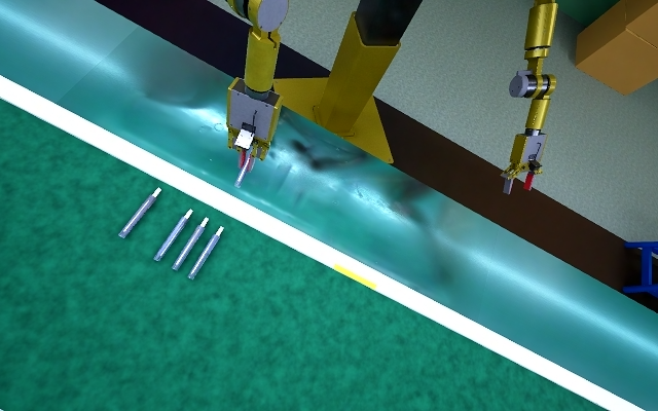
Distance of the clear tube at <184, 221> from the lens? Reply in plain English. -> The clear tube at <184, 221> sits about 697 mm away.
What is the true 3D distance from the clear tube at <184, 221> to the point at <175, 299>? Reply in plain English. -> Roughly 174 mm.
Which has the lower depth value, the point at <137, 343> or the point at <209, 142>? Reply in plain English. -> The closer one is the point at <137, 343>.
How far away does the point at <482, 286> sit from the point where this was shot? Reply in plain English. -> Estimated at 852 mm.
The point at <6, 118> to the point at <137, 343>, how far? Reply in plain English. -> I get 593 mm.
